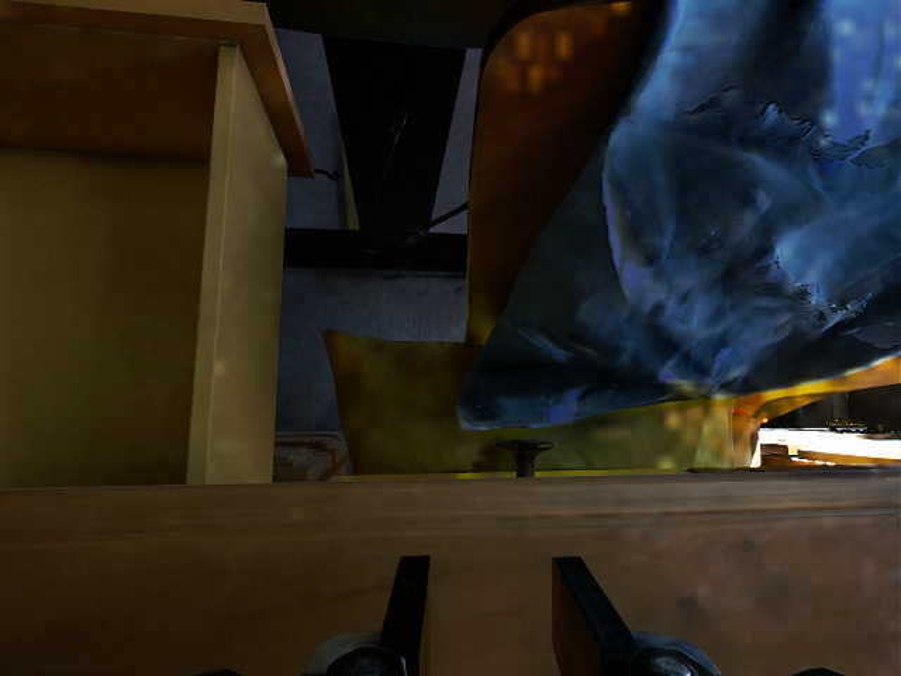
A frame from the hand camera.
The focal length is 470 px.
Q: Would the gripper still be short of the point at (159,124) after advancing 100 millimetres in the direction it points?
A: Yes.
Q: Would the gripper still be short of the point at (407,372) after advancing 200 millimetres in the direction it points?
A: Yes.
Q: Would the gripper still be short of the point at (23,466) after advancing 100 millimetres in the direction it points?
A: Yes.
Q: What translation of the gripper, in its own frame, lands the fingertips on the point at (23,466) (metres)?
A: It's 0.270 metres to the left, 0.012 metres down and 0.176 metres forward in the gripper's frame.
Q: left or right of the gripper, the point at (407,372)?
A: Left, no doubt.
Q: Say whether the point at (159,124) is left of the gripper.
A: Yes.
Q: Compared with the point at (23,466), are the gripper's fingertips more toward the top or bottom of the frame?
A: The gripper's fingertips are closer to the bottom edge than the point at (23,466).
